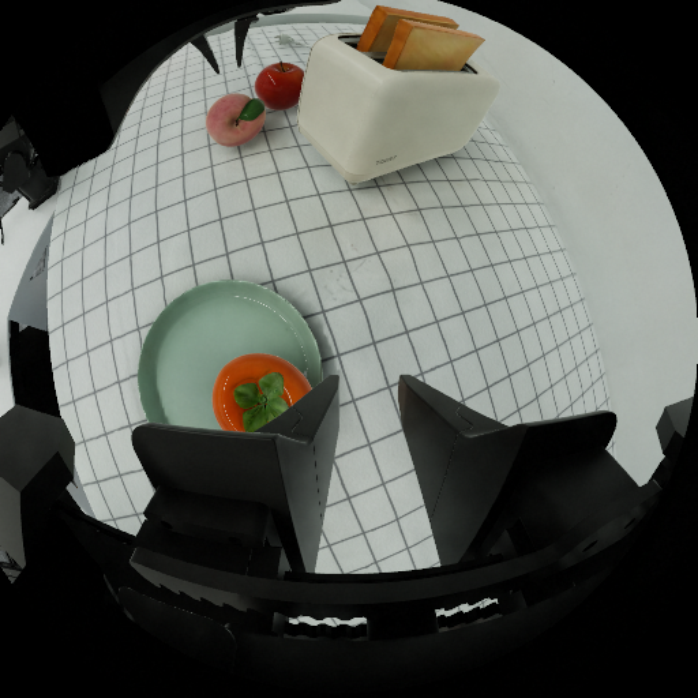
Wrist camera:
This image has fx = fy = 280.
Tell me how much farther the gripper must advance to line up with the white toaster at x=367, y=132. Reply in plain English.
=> Something like 0.17 metres.
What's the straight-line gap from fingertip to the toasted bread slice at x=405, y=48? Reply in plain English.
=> Looks like 0.27 metres.
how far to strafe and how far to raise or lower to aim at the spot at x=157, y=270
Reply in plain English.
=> 0.22 metres to the left and 0.04 metres up, then it's aligned.
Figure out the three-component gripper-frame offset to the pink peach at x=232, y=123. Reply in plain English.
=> It needs 0.15 metres to the left, 0.22 metres up and 0.23 metres forward.
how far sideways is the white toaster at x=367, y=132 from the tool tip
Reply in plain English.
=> Roughly 0.01 metres to the right.
